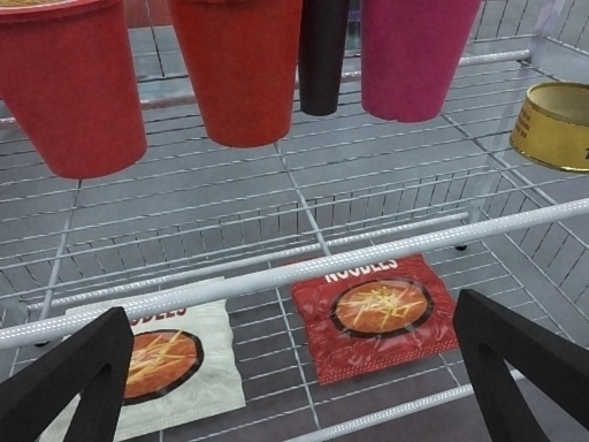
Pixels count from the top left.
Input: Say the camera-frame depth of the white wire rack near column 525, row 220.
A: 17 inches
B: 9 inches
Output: B
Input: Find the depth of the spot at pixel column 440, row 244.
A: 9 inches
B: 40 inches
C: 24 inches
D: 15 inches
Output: A
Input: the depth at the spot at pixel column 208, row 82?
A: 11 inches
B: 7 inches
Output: A
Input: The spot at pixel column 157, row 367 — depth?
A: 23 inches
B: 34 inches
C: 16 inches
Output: C
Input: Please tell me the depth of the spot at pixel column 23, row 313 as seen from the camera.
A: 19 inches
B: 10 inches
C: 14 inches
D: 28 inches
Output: A
